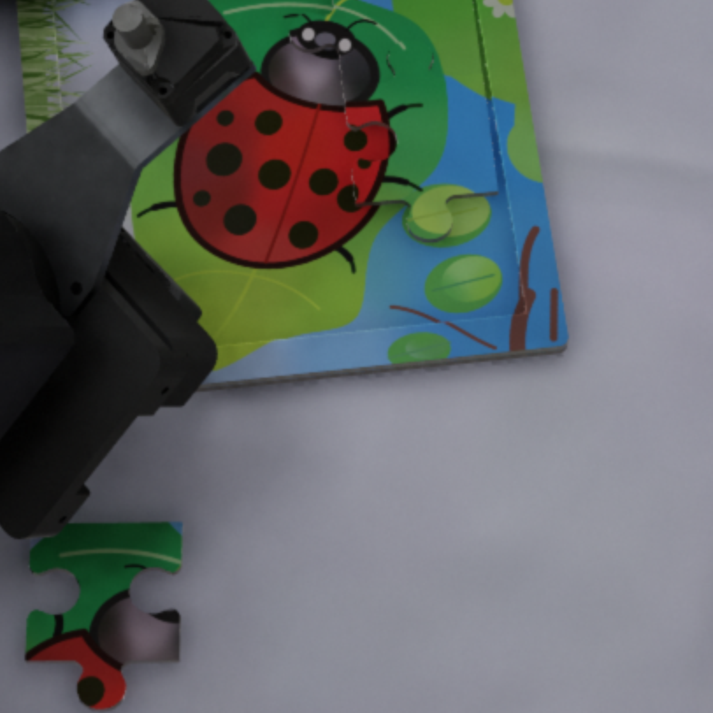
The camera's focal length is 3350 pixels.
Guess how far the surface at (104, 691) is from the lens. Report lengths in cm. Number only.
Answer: 90.0
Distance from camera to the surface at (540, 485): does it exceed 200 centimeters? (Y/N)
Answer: N
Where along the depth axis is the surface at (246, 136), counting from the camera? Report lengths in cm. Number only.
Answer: 98.3
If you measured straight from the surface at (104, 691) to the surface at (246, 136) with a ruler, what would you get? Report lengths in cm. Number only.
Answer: 17.9
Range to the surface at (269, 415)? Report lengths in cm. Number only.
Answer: 94.2
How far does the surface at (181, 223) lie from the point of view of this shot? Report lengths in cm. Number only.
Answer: 96.9
